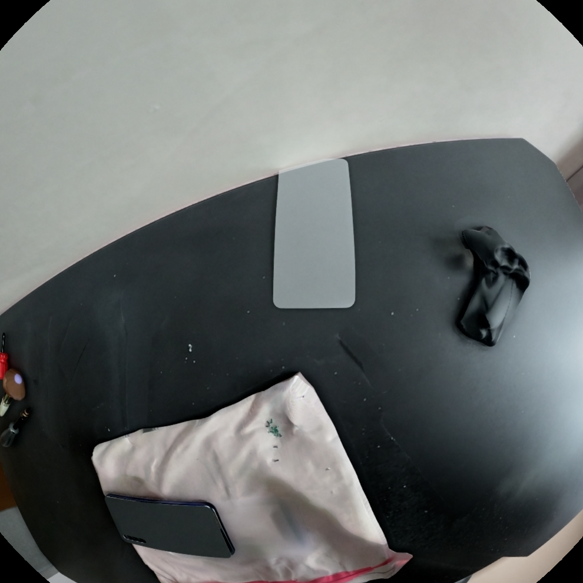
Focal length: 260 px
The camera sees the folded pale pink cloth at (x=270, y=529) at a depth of 18 centimeters.
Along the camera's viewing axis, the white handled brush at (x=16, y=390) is 23 centimeters out.
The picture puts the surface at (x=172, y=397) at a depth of 22 centimeters.
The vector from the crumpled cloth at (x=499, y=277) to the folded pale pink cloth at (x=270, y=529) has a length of 33 centimeters.
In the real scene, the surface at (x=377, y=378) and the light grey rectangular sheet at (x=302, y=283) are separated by 11 centimeters, point to point.
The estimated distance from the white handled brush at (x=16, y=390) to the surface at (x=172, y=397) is 32 centimeters.
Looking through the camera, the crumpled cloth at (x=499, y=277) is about 20 centimeters away.
